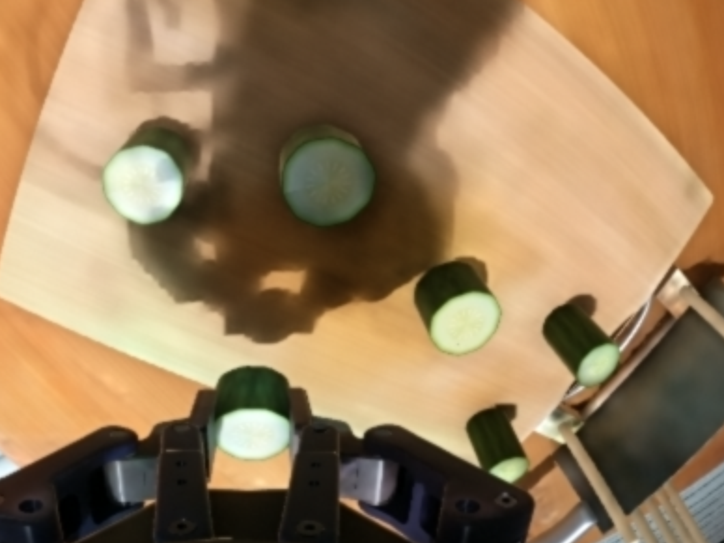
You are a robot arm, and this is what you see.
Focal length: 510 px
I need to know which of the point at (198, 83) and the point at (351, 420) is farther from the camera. the point at (351, 420)
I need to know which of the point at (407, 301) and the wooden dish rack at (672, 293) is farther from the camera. the wooden dish rack at (672, 293)
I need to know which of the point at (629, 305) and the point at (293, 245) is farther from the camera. the point at (629, 305)
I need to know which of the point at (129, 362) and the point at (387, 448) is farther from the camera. the point at (129, 362)
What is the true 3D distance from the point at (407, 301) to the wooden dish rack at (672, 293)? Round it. 0.19 meters
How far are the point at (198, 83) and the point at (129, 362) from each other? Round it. 0.16 meters
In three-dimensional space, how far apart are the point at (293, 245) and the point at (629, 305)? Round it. 0.20 meters
